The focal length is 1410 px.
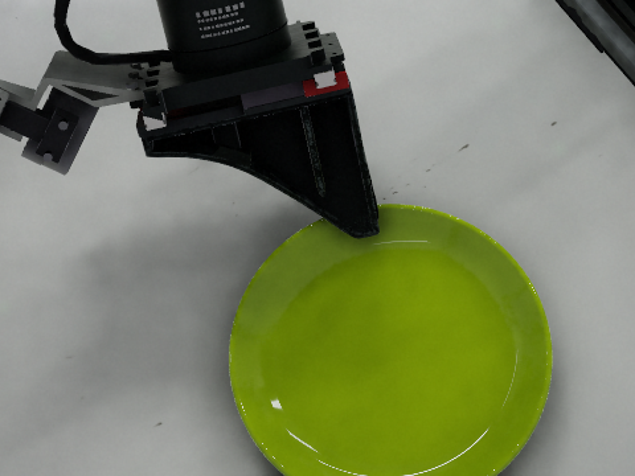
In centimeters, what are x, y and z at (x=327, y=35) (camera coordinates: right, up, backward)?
(0.5, 9.9, -68.3)

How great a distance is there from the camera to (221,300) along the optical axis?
70.7cm

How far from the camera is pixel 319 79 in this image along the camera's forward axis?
0.631 meters

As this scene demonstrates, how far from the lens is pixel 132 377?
69.3 centimetres

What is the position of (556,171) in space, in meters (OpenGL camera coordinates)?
(0.123, 0.034, -0.724)

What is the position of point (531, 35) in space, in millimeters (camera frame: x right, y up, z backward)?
(116, 110, -760)

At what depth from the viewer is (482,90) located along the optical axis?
0.747m

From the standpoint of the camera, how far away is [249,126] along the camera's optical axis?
665 mm

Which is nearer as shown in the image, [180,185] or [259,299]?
[259,299]

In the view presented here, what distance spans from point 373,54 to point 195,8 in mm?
160

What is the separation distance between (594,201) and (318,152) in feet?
0.489

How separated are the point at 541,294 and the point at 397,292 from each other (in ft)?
0.237

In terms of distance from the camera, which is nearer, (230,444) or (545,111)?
(230,444)

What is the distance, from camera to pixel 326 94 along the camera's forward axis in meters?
0.638

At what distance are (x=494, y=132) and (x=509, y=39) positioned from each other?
0.192 feet

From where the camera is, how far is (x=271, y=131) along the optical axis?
66.7cm

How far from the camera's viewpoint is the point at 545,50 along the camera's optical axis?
29.72 inches

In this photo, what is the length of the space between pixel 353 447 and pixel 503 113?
20.0 cm

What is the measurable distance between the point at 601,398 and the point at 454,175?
139mm

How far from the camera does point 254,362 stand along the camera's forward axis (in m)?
0.674
